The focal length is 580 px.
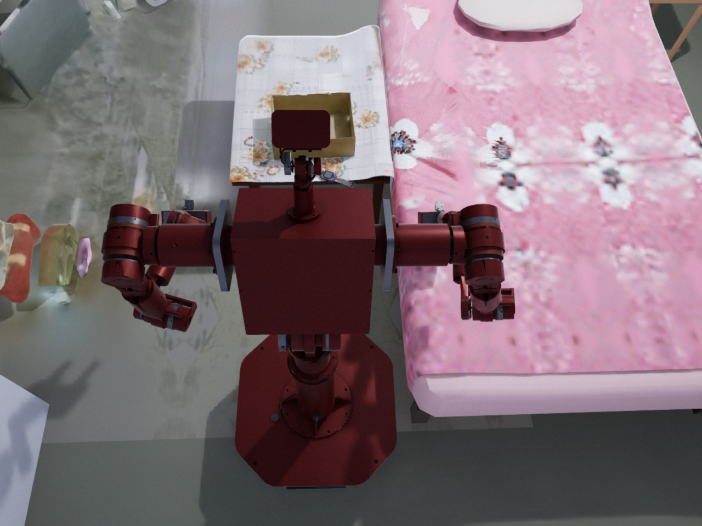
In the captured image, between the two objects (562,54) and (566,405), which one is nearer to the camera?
(566,405)

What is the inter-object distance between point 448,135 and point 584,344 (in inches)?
37.53

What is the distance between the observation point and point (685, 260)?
6.912ft

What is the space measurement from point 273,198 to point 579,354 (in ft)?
4.063

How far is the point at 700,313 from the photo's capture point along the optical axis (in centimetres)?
201.0

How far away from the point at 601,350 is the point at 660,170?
0.836 m

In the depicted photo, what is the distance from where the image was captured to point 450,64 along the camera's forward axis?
253.0 centimetres

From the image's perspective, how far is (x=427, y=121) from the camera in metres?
2.352

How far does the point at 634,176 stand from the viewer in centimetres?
229.1

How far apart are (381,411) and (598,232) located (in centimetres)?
103.6

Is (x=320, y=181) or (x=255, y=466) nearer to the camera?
(x=255, y=466)

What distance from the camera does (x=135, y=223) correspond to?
1.232 m

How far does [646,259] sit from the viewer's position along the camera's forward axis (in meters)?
2.115

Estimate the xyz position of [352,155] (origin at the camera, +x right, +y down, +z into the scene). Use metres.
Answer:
(0.008, -0.425, 2.302)

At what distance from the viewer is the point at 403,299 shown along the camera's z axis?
6.753 feet

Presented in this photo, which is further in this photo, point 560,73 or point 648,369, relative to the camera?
point 560,73

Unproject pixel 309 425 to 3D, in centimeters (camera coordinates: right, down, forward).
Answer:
(-14.5, 56.8, 204.1)

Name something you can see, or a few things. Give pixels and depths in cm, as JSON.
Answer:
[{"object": "olive-green angular block", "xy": [52, 245], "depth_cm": 241.9}]
